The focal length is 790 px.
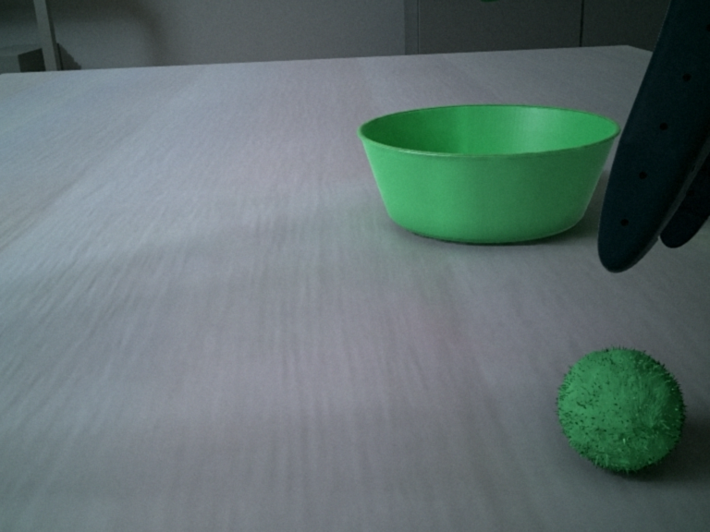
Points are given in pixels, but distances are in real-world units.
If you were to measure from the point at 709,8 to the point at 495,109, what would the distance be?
256mm

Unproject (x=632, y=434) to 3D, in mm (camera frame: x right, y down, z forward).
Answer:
(59, 36, 168)

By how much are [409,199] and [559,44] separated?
1759 mm

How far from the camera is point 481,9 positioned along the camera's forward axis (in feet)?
6.261

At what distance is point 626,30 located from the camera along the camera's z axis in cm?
193.1

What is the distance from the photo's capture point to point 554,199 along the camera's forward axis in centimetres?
31.7

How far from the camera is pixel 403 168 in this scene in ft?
1.052

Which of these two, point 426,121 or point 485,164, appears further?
point 426,121

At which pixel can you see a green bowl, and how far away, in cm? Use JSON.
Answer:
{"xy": [480, 189], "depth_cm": 31.0}

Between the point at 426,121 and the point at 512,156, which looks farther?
the point at 426,121

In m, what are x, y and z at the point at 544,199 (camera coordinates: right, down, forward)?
(0.076, -0.026, 0.315)

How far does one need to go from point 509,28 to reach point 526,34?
0.146 ft

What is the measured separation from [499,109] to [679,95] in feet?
0.843

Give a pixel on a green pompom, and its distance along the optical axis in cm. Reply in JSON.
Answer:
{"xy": [605, 396], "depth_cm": 16.9}

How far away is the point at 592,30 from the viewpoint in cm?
193.0

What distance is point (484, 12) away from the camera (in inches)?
75.23

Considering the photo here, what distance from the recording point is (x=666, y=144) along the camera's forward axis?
15.0 cm

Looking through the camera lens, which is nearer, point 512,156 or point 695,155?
point 695,155

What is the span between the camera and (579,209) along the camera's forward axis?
0.333 meters
